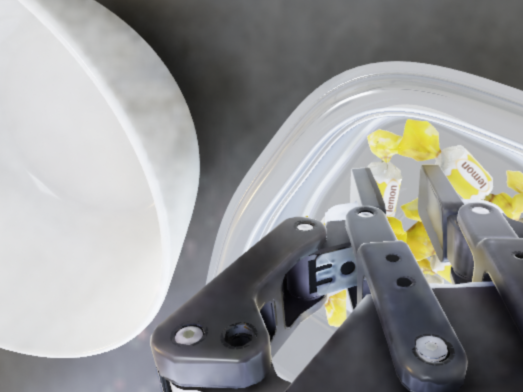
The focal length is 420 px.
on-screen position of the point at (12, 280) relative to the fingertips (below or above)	below
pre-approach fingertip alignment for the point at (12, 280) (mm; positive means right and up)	-178, -52
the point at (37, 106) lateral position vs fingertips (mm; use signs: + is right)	-166
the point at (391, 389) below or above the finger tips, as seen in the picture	below
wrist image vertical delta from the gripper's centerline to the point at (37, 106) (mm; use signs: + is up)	21
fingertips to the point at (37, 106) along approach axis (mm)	54
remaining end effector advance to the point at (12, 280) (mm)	12
